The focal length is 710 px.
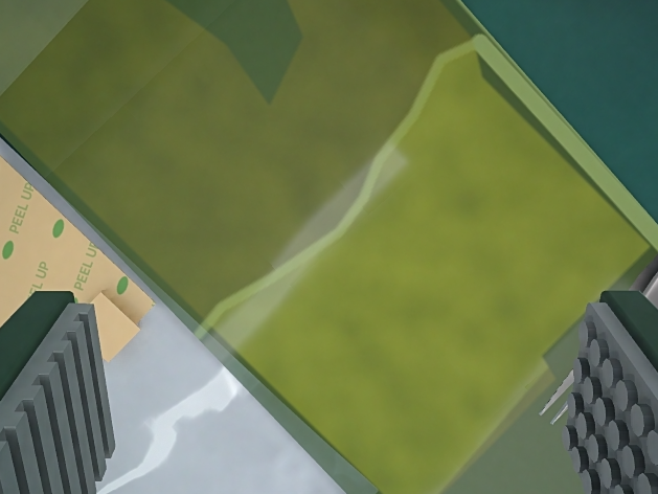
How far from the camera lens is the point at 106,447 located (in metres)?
0.092

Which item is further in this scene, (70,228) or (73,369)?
(70,228)

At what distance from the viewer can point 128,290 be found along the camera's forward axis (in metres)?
0.226

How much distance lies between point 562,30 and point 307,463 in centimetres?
15.9

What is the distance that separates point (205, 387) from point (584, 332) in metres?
0.165

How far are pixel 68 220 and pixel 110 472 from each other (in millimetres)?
83

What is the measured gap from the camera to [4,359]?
0.240 ft

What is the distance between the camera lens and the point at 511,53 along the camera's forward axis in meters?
0.221

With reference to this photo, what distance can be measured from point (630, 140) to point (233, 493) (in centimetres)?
17.0

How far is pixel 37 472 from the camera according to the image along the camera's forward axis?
0.069 m

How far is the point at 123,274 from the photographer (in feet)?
0.739

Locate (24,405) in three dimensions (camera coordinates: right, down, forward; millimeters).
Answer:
(-29, 15, 69)

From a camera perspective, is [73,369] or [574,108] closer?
[73,369]

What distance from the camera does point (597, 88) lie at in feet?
0.730

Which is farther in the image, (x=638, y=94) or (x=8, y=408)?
(x=638, y=94)

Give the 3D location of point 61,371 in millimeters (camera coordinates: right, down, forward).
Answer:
(-29, 13, 77)

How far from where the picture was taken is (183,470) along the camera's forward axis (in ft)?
0.763

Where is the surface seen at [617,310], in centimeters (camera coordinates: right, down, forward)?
(3.4, 0.7, 8.3)

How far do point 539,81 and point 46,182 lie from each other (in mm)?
157

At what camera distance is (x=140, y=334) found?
0.228 metres

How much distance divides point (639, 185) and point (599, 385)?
0.534 feet
